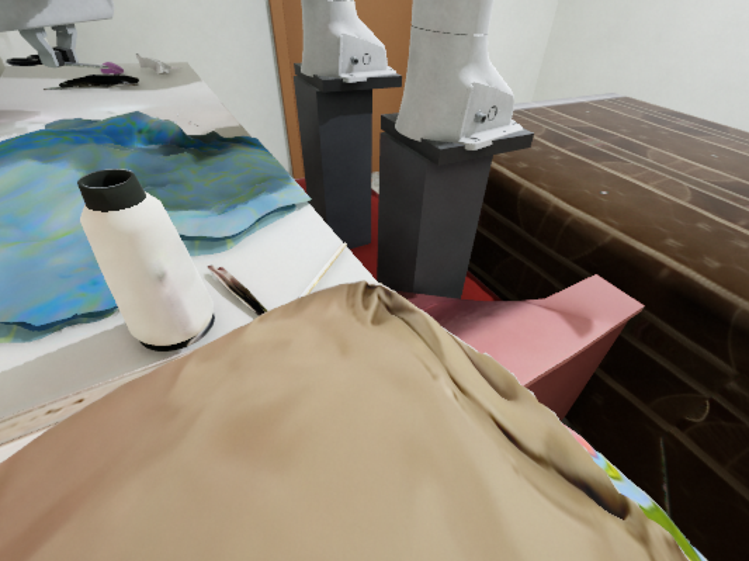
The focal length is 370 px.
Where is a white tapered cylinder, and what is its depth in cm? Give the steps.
Position in the image: (142, 246)
Endpoints: (98, 170), (186, 347)
Apparent size = √((186 − 98)² + (347 − 170)²) = 198 px
Actual size ≈ 11.9 cm
Depth = focal length × actual size / apparent size = 370 × 11.9 / 198 = 22.2 cm
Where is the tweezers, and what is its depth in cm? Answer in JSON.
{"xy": [246, 295], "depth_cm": 29.3}
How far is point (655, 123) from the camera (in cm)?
153.7
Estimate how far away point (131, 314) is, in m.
0.23
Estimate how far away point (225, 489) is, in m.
0.11
